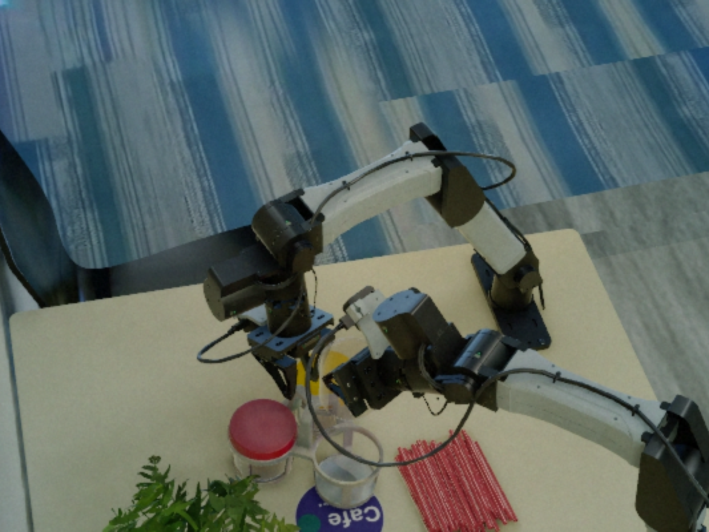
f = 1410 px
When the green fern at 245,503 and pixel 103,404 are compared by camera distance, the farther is pixel 103,404.
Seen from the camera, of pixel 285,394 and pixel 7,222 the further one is pixel 7,222.
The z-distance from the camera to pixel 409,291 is 163 cm.
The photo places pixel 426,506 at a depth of 192 cm.
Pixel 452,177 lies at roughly 178 cm from the camera.
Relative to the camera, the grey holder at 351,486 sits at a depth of 187 cm.
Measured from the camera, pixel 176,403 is 203 cm away.
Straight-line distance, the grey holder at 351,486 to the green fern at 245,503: 19 cm.
